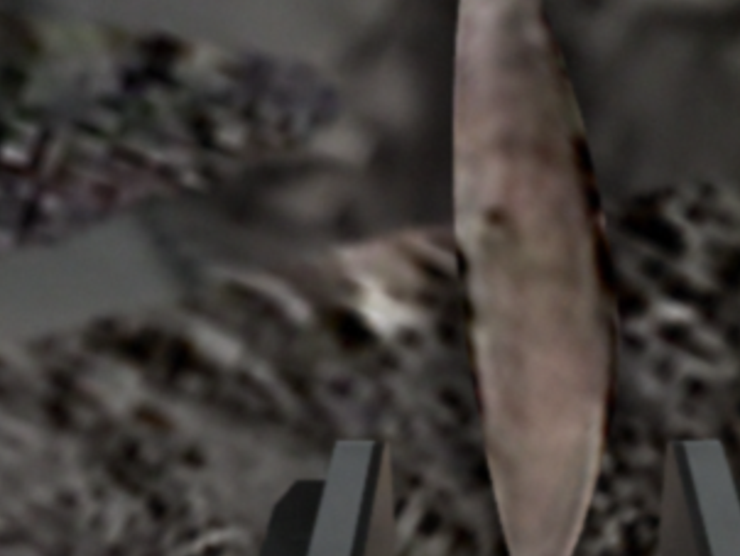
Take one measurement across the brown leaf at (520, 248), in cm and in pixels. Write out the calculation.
True span ≈ 2.5 cm
Endpoints: (456, 255), (607, 239)
Span in the image = √((607 − 456)² + (255 − 239)²) = 152 px
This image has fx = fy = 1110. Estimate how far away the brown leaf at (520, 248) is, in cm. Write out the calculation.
Depth = focal length × true span ÷ span in the image = 1110 × 2.5 ÷ 152 = 18.3 cm
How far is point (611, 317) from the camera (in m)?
0.18
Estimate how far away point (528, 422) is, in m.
0.19
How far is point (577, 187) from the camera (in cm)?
17.3
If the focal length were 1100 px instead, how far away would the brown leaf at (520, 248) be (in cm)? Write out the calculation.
Depth = focal length × true span ÷ span in the image = 1100 × 2.5 ÷ 152 = 18.1 cm
